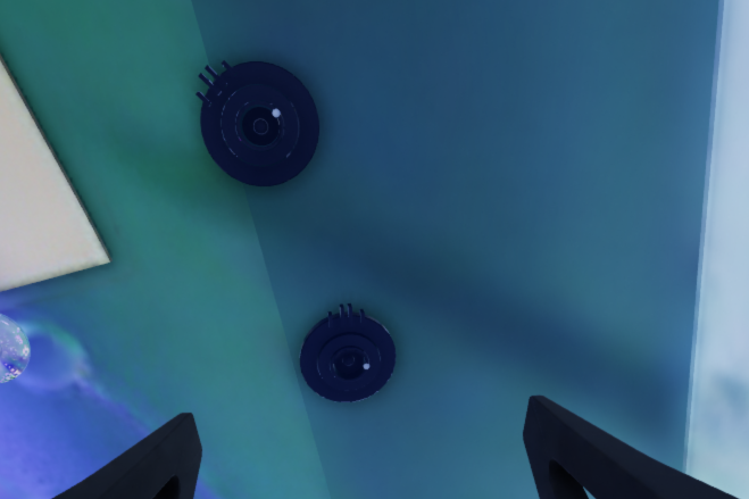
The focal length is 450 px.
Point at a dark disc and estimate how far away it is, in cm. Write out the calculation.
Position in the image: (275, 114)
Edges: (200, 123), (319, 123)
Apparent size = 319 − 200 = 119 px
True size ≈ 5.4 cm
Depth = focal length × true size / apparent size = 450 × 5.4 / 119 = 20.4 cm
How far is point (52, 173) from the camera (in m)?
0.207
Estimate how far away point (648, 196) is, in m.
0.248
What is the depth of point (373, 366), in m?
0.250
